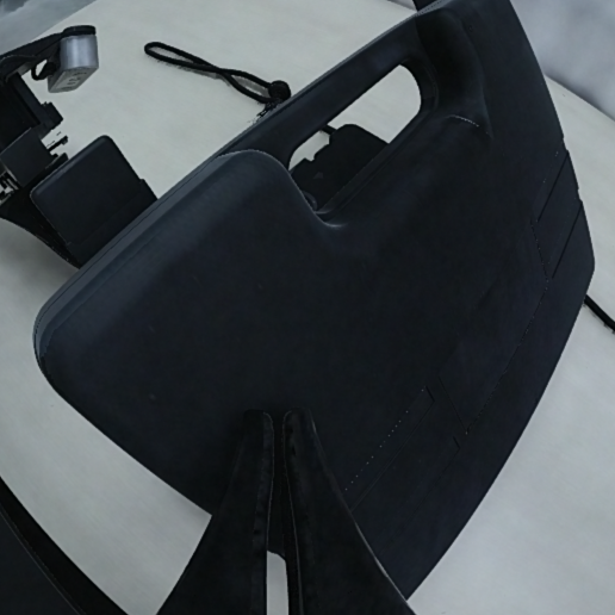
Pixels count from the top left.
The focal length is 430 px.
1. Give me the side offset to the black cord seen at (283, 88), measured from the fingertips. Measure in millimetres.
Looks like 13mm to the right.
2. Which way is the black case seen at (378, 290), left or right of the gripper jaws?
The black case seen at (378, 290)? right.
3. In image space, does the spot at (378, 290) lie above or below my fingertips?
The spot at (378, 290) appears above the fingertips in the frame.
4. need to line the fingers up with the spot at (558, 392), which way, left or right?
Going by the photo, right.
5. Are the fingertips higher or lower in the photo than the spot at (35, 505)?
The fingertips are higher in the photo.
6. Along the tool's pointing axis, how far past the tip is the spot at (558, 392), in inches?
Close to 3.8in.
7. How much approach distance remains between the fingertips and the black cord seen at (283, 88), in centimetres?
35.2cm in the pointing direction.
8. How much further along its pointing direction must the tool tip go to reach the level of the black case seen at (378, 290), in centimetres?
Still 3.8cm.
